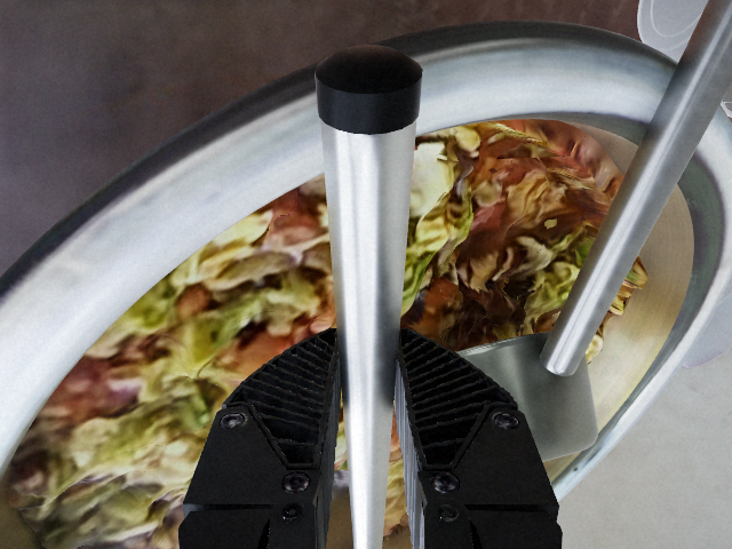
farther object (the long steel ladle seen at (555, 416) | the stew portion seen at (511, 235)) - the stew portion
farther object (the spot at pixel (639, 332) | the spot at pixel (217, 518)) - the spot at pixel (639, 332)
farther object (the spot at pixel (574, 146) | the spot at pixel (657, 530)) - the spot at pixel (657, 530)
lens-to-spot at pixel (313, 47) distance - 286 millimetres
depth reading for the spot at pixel (350, 539) - 292 millimetres
the spot at pixel (310, 42) z distance from camera - 284 millimetres
